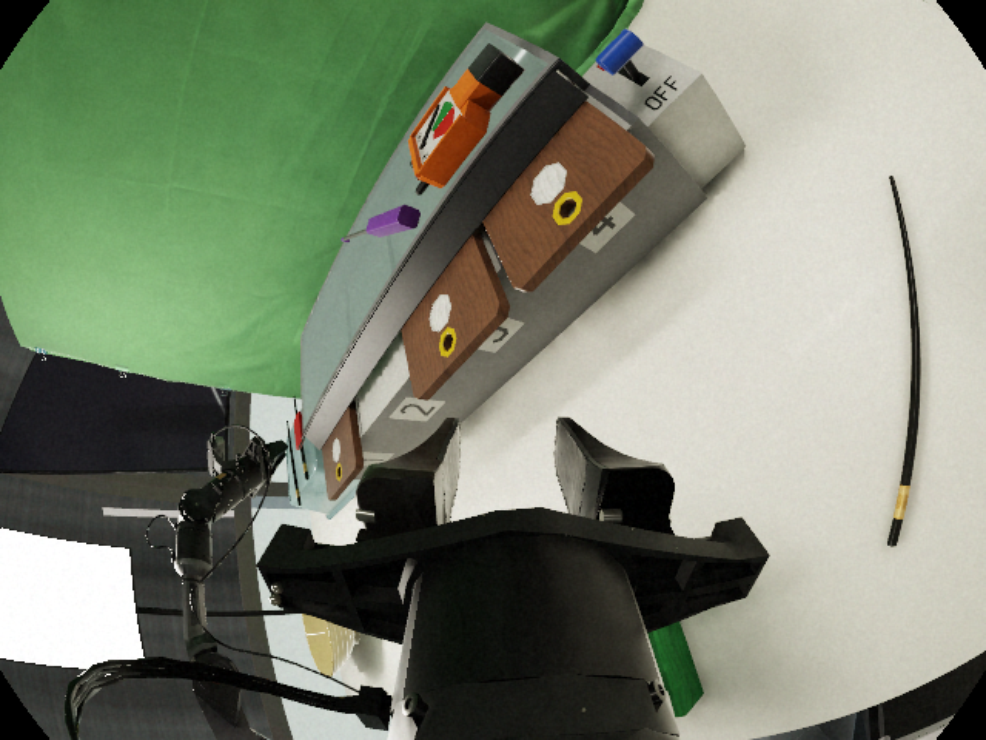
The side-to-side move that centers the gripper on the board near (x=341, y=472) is 19.1 cm to the left.
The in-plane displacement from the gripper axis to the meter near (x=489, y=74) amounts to 1.1 cm to the left and 21.1 cm up.
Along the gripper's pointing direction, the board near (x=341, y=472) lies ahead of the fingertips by 22.3 cm.
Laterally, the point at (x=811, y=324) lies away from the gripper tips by 20.0 cm to the right.
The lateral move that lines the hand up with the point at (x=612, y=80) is 8.4 cm to the right.
